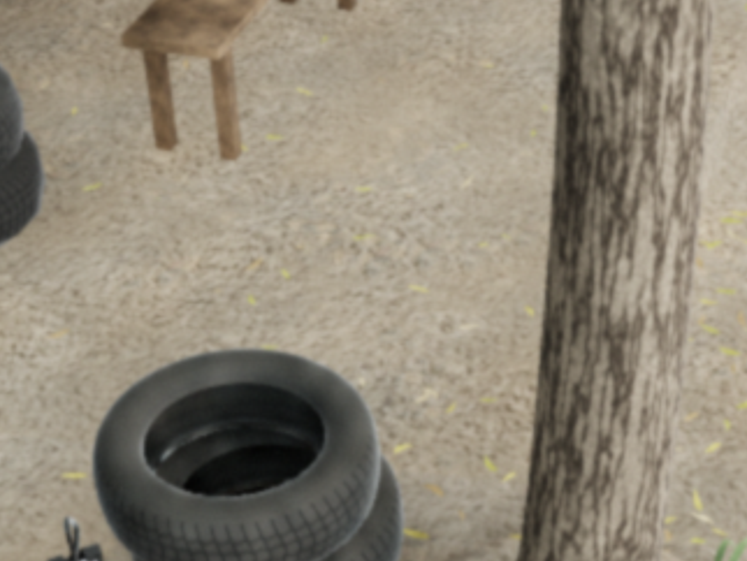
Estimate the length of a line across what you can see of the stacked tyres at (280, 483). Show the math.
Physical span ≈ 55.7 cm
Edges: (122, 544), (380, 445)
Span in pixels = √((380 - 122)² + (544 - 445)²) = 276 px
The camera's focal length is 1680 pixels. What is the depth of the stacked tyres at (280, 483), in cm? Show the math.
Distance from the camera = focal length × physical span / span in pixels = 1680 × 55.7 / 276 = 339.0 cm
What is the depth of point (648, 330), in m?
2.74
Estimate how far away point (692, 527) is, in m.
3.88
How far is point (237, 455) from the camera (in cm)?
387.5
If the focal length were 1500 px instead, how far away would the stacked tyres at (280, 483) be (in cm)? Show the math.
Distance from the camera = focal length × physical span / span in pixels = 1500 × 55.7 / 276 = 302.7 cm
